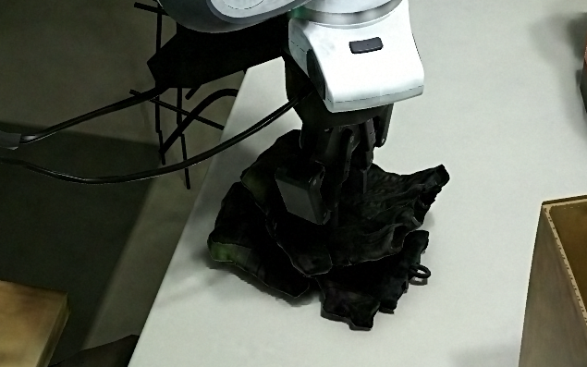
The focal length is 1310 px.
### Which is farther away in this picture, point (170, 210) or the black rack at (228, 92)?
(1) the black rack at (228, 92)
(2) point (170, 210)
(2) point (170, 210)

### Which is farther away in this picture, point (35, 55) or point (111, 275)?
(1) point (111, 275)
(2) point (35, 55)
(2) point (35, 55)

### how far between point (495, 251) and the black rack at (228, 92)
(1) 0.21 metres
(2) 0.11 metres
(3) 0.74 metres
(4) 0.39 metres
(3) 0.74 metres

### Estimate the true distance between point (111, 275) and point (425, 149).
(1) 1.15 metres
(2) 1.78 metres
(1) 1.15 metres

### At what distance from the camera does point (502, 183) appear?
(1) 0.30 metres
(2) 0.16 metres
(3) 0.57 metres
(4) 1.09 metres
(4) 1.09 metres

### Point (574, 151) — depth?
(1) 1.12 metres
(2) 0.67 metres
(1) 1.12 metres

